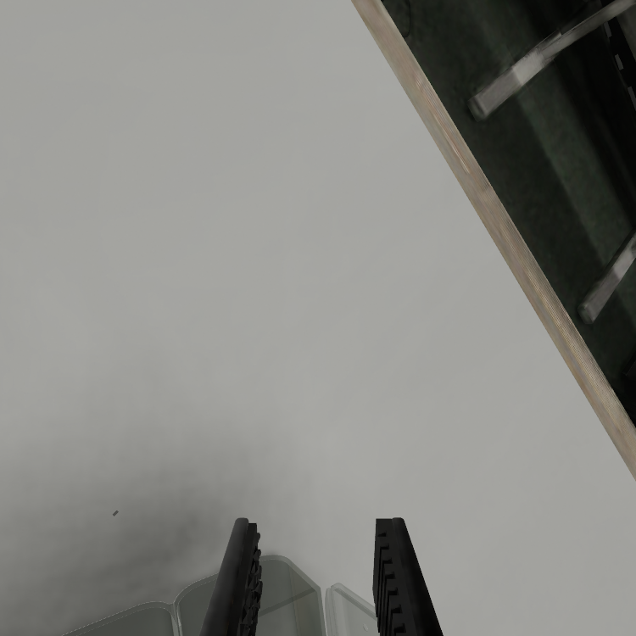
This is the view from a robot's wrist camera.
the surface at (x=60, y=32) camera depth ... 8in
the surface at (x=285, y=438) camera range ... 10in
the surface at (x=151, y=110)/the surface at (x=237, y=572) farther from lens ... The surface at (x=151, y=110)
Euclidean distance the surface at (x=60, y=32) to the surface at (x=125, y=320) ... 5in
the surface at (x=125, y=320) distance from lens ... 8in
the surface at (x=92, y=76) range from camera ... 8in
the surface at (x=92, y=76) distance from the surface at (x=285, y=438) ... 8in
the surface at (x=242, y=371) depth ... 9in
